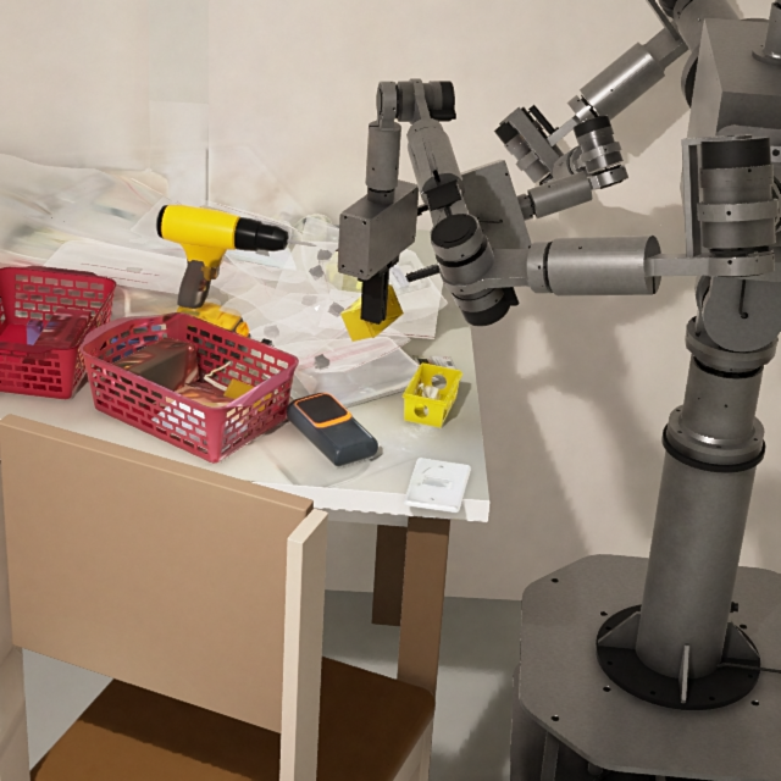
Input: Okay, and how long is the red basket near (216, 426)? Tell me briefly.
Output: The physical length of the red basket near (216, 426) comes to roughly 29cm.
